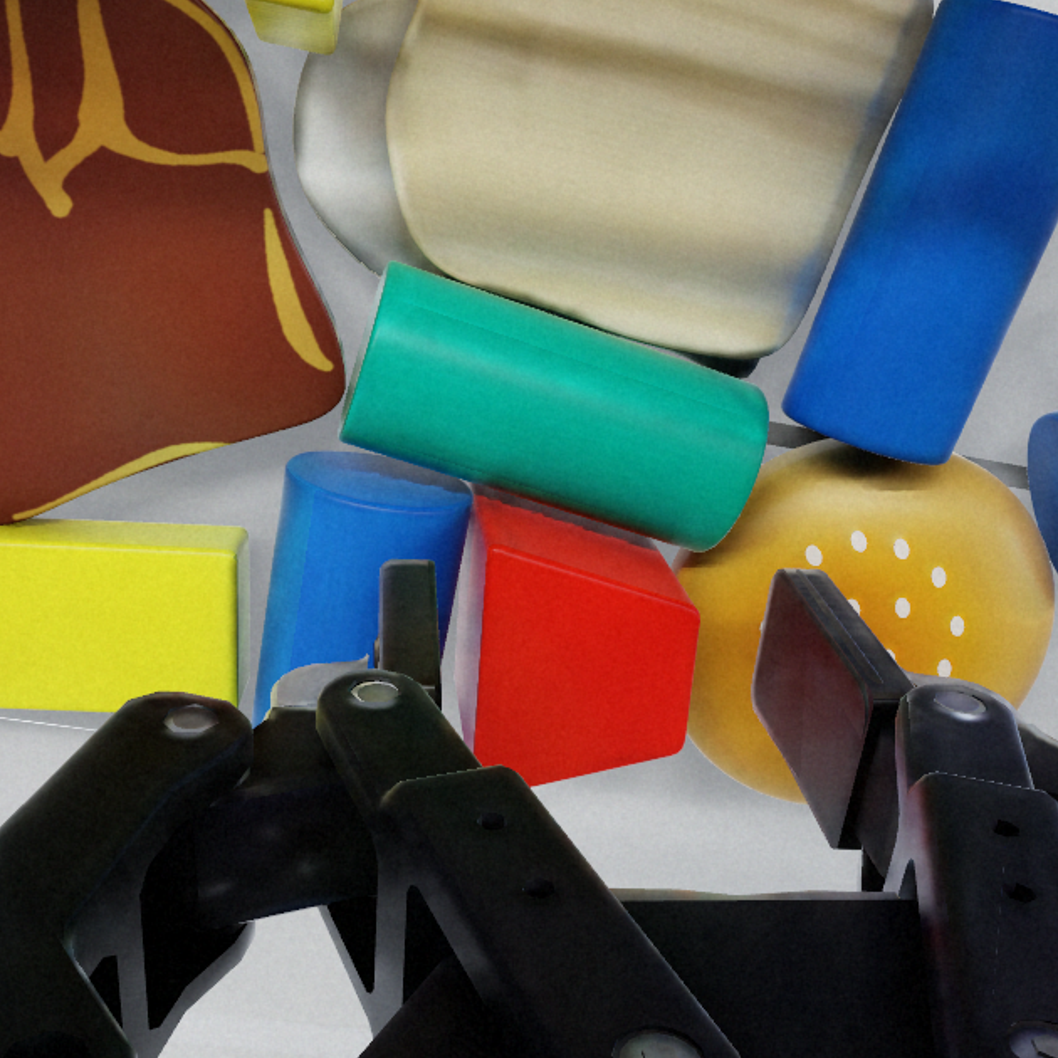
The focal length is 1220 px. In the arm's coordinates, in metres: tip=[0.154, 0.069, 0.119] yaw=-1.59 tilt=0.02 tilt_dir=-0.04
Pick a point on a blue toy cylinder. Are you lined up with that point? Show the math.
Blue toy cylinder: pixel (1005, 180)
Going straight down, the gripper lands at: (555, 527)
Gap right in the picture: about 0.053 m
Gap up in the picture: about 0.061 m
Picture right, in the arm's axes = (cos(yaw), sin(yaw)) = (cos(-1.59), sin(-1.59)) = (-0.019, -1.000)
Picture up, in the arm's axes = (-sin(yaw), cos(yaw)) = (1.000, -0.019)
Move = gap right * picture right + gap up * picture up = 0.053 * (-0.019, -1.000) + 0.061 * (1.000, -0.019) = (0.060, -0.054) m
Target = tip + move = (0.154, 0.069) + (0.060, -0.054) = (0.214, 0.015) m
Distance to move = sqrt(0.060^2 + (-0.054)^2) = 0.081 m
Lined up (within 0.02 m)? 0.081 >= 0.02, so no
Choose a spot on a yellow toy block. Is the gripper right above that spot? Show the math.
Yellow toy block: pixel (86, 590)
Going straight down, the gripper lands at: (555, 527)
Gap right in the picture: about -0.076 m
Gap up in the picture: about -0.007 m
Picture right, in the arm's axes = (cos(yaw), sin(yaw)) = (cos(-1.59), sin(-1.59)) = (-0.019, -1.000)
Picture up, in the arm's axes = (-sin(yaw), cos(yaw)) = (1.000, -0.019)
Move = gap right * picture right + gap up * picture up = -0.076 * (-0.019, -1.000) + (-0.007) * (1.000, -0.019) = (-0.006, 0.076) m
Target = tip + move = (0.154, 0.069) + (-0.006, 0.076) = (0.148, 0.145) m
Distance to move = sqrt((-0.006)^2 + 0.076^2) = 0.076 m
Lined up (within 0.02 m)? 0.076 >= 0.02, so no
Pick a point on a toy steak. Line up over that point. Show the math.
Toy steak: pixel (116, 190)
Going straight down, the gripper lands at: (555, 527)
Gap right in the picture: about -0.069 m
Gap up in the picture: about 0.052 m
Picture right, in the arm's axes = (cos(yaw), sin(yaw)) = (cos(-1.59), sin(-1.59)) = (-0.019, -1.000)
Picture up, in the arm's axes = (-sin(yaw), cos(yaw)) = (1.000, -0.019)
Move = gap right * picture right + gap up * picture up = -0.069 * (-0.019, -1.000) + 0.052 * (1.000, -0.019) = (0.053, 0.068) m
Target = tip + move = (0.154, 0.069) + (0.053, 0.068) = (0.207, 0.137) m
Distance to move = sqrt(0.053^2 + 0.068^2) = 0.086 m
Lined up before the move (within 0.02 m)? 0.086 >= 0.02, so no
